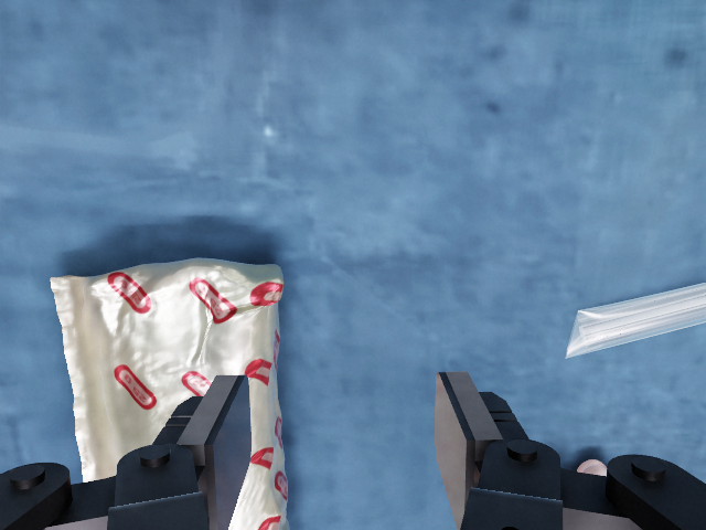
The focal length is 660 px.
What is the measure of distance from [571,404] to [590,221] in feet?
0.279

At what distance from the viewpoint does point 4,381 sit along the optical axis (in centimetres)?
29.4

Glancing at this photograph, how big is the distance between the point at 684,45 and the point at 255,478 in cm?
23.3

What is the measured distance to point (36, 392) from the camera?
29.6cm

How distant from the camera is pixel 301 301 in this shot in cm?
28.0

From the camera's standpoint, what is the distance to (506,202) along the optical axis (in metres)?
0.265

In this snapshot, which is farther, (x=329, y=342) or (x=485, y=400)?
(x=329, y=342)

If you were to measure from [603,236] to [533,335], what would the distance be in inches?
2.00

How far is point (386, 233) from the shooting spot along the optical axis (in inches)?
10.62

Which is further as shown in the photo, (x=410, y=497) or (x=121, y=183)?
(x=410, y=497)

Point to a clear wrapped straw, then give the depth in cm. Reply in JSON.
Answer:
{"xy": [673, 308], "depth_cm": 26.7}

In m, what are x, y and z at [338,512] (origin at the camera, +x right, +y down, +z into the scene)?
(-0.007, 0.119, 0.316)

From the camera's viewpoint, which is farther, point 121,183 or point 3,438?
point 3,438

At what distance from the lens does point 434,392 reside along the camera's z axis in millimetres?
294

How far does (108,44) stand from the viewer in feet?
0.809

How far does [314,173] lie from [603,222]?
0.389 feet

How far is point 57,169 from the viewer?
262 millimetres

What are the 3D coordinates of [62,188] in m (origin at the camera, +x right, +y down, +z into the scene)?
(-0.117, -0.031, 0.265)
